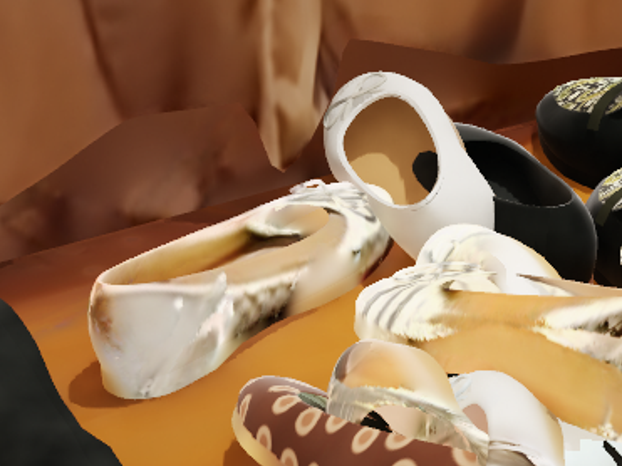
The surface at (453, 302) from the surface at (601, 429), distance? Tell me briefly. Around 108 mm, point to point.
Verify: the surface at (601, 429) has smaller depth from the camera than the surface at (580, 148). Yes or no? yes
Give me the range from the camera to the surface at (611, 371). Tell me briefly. I'd estimate 888 mm.
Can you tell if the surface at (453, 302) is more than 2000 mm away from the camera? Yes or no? no
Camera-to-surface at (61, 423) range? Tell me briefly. Estimated at 965 mm.
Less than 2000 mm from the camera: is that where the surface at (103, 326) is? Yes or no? yes
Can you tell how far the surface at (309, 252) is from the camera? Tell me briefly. 1148 mm.
